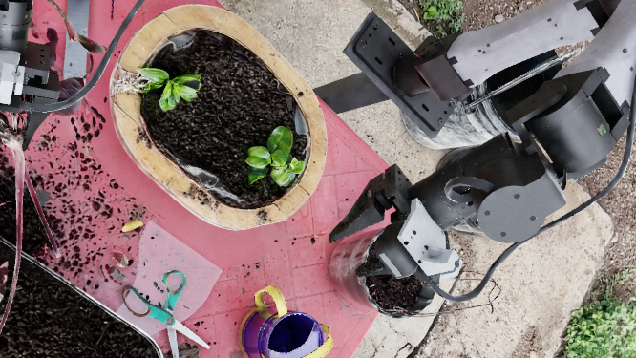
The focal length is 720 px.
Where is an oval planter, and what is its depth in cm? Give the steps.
Pixel: (200, 144)
Edge pixels: (133, 34), (303, 204)
Apparent size = sqrt((303 - 133)^2 + (204 - 34)^2) = 240 px
True size: about 30.8 cm
Distance from the camera = focal length * true size / apparent size = 720 * 30.8 / 240 = 92.4 cm
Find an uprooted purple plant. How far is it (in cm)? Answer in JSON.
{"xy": [6, 136], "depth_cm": 71.1}
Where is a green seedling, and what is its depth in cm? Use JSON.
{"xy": [259, 162], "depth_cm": 93.4}
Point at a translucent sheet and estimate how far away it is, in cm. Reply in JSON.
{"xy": [206, 273], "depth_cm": 102.3}
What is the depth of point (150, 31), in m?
0.884
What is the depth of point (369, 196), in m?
0.763
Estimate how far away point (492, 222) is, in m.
0.637
